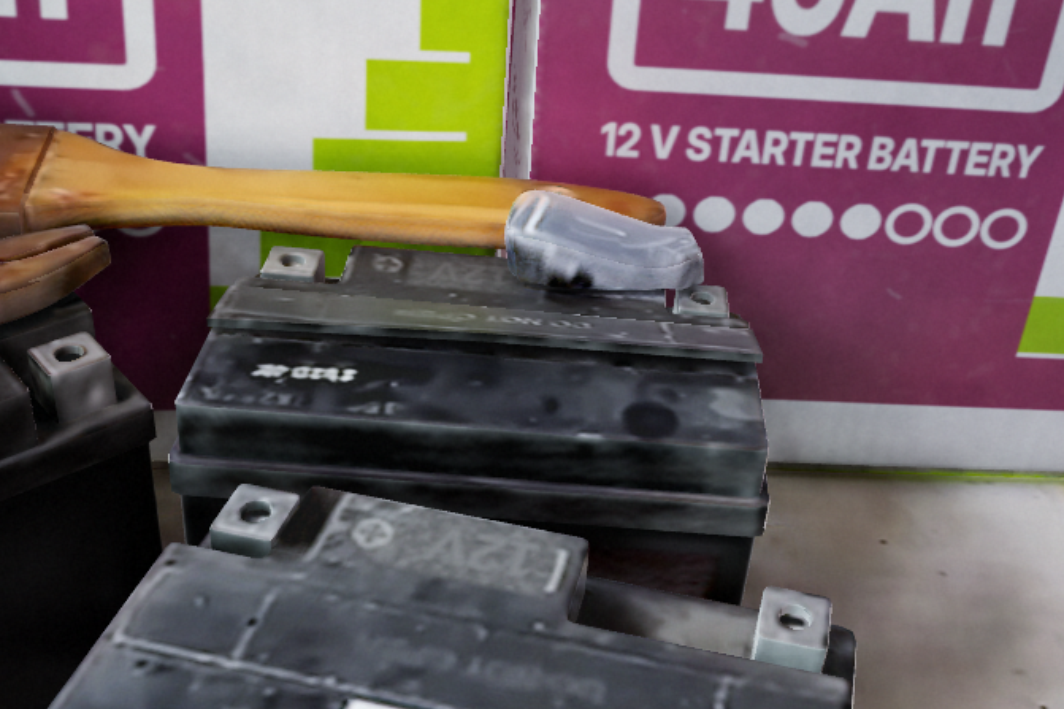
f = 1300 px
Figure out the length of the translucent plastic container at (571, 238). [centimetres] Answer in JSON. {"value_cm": 4.5}
